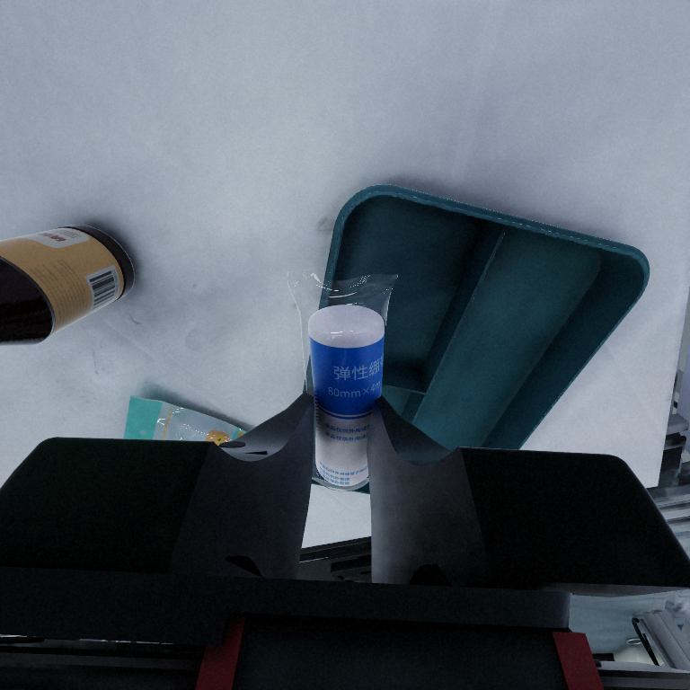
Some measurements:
the brown bottle @ 85,269 z-depth: 148 mm
est. distance the brown bottle @ 85,269 to point 217,22: 127 mm
point 619,281 depth from viewpoint: 155 mm
measured distance point 619,281 to point 439,432: 150 mm
camera-to-point 217,22 distance: 125 mm
estimated depth of point 308,210: 161 mm
